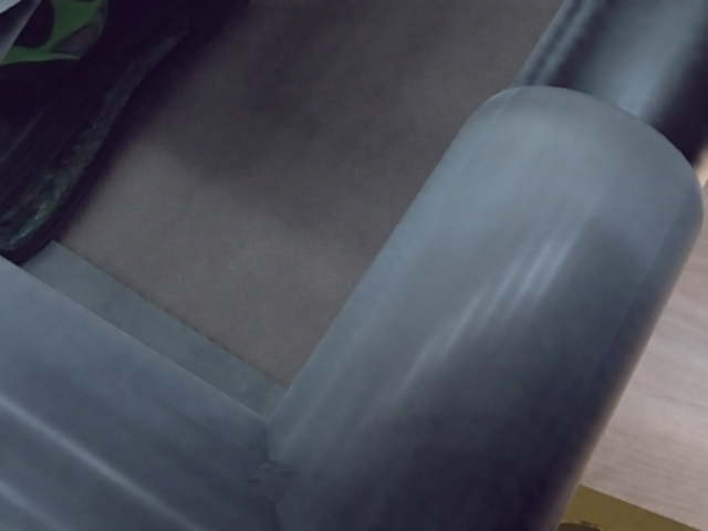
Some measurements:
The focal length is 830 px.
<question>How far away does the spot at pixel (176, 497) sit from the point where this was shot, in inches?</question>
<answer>1.1 in</answer>
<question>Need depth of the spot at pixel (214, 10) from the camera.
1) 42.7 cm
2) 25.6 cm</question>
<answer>2</answer>
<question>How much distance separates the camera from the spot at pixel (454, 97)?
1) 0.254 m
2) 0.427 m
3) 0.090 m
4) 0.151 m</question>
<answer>1</answer>
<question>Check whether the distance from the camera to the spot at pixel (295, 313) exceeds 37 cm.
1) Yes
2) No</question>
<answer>2</answer>
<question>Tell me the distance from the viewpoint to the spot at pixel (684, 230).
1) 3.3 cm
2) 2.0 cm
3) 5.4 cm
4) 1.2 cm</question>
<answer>1</answer>
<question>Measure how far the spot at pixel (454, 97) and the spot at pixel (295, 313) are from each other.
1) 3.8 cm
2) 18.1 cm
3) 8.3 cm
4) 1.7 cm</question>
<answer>3</answer>
